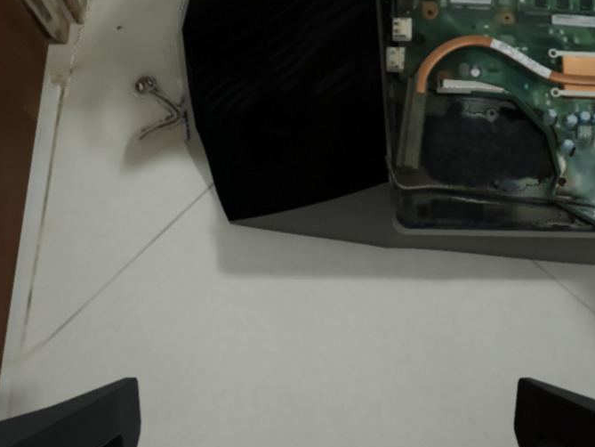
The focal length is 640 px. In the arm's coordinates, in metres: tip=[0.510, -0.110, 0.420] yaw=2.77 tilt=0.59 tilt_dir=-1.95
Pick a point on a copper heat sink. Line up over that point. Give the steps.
Copper heat sink: pixel (586, 74)
Going straight down, the gripper lands at: (310, 411)
Offset right in the image ~ 0.168 m
Offset up in the image ~ 0.194 m
Image right, in the arm's axes = (cos(yaw), sin(yaw)) = (cos(2.77), sin(2.77)) = (-0.932, 0.363)
Image up, in the arm's axes = (-sin(yaw), cos(yaw)) = (-0.363, -0.932)
Move = offset right * image right + offset up * image up = 0.168 * (-0.932, 0.363) + 0.194 * (-0.363, -0.932) = (-0.227, -0.120) m
New position = tip + move = (0.510, -0.110) + (-0.227, -0.120) = (0.283, -0.230) m
Length of the move = sqrt((-0.227)**2 + (-0.120)**2) = 0.257 m
Lined up before moving (within 0.02 m)? 0.257 >= 0.02, so no
